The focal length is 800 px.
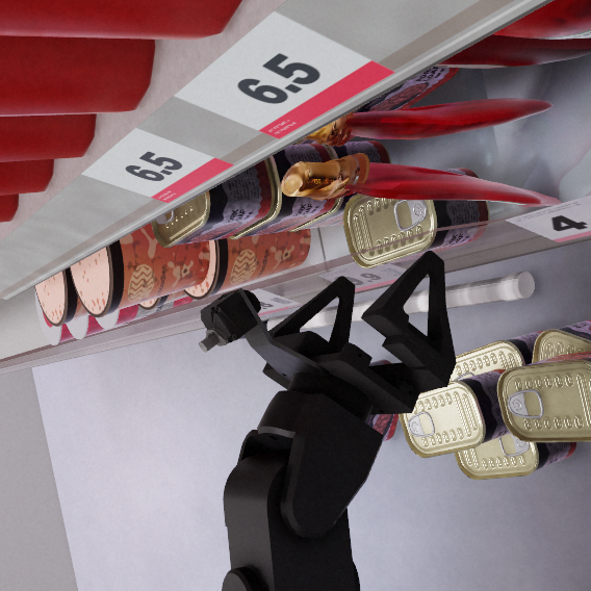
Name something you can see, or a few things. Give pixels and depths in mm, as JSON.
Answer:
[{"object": "white rod", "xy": [507, 284], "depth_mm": 708}, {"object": "red ketchup pouch", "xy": [389, 184], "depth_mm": 422}, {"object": "thin ketchup pouch", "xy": [416, 128], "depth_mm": 407}]

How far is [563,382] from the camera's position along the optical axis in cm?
56.1

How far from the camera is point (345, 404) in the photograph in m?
0.51

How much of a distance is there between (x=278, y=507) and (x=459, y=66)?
0.27 meters

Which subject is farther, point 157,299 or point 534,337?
point 157,299

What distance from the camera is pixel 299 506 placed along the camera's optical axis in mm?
466

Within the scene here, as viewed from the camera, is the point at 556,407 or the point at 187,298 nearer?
the point at 556,407

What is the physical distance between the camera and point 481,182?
1.538 ft

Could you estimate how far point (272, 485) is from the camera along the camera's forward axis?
469 mm

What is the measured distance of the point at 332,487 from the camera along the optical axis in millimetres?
480

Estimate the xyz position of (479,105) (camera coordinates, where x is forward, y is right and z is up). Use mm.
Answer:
(451, 102, 106)

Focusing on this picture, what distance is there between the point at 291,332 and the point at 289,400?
0.09 m

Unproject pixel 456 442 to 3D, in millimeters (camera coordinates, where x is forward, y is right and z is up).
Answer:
(660, 133, -122)

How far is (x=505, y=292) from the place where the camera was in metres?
0.71

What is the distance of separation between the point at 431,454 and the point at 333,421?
9.02 inches

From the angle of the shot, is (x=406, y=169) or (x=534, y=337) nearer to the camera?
(x=406, y=169)

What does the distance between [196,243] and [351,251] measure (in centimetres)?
14.7

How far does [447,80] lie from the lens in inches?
23.11
